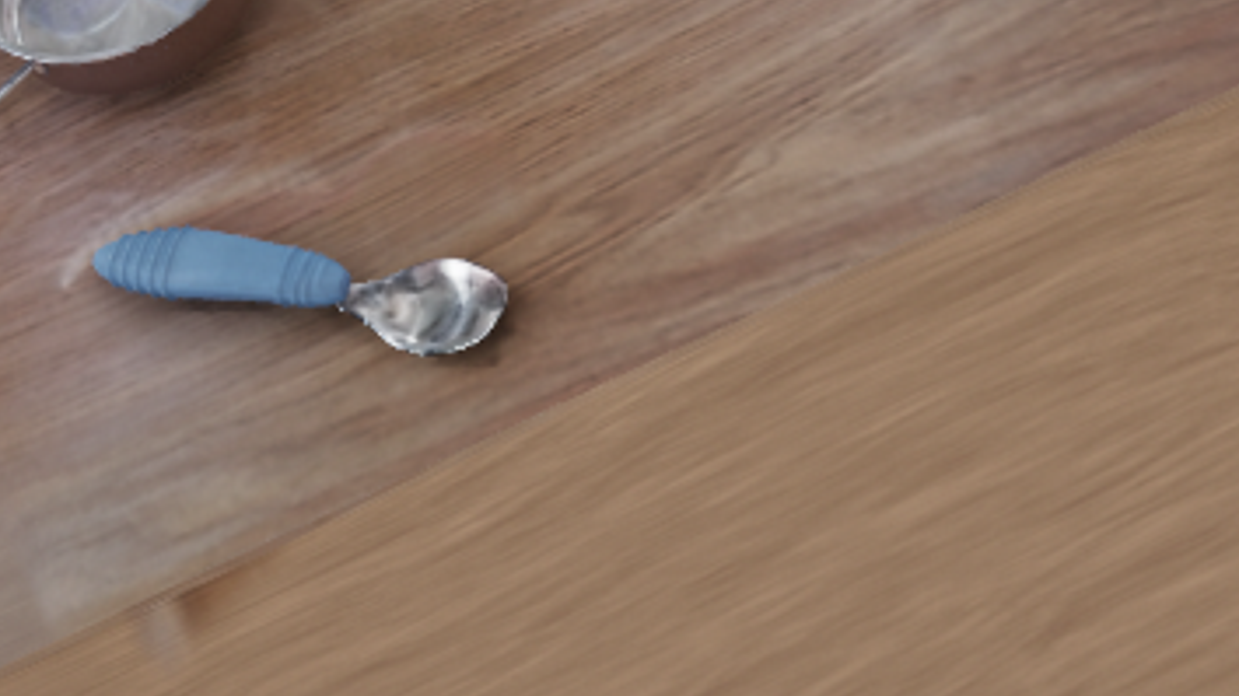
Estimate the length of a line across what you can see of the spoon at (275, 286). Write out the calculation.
Real size ≈ 13.1 cm
Opposite edges: (94, 264), (500, 314)
Apparent size = √((500 − 94)² + (314 − 264)²) = 409 px
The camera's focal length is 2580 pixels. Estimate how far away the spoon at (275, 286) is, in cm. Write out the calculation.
Depth = focal length × real size ÷ apparent size = 2580 × 13.1 ÷ 409 = 82.6 cm
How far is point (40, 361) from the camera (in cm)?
79.2
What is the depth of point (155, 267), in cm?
78.4
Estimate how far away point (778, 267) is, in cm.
77.3
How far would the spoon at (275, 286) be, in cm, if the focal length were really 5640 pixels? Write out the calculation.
Depth = focal length × real size ÷ apparent size = 5640 × 13.1 ÷ 409 = 180.6 cm
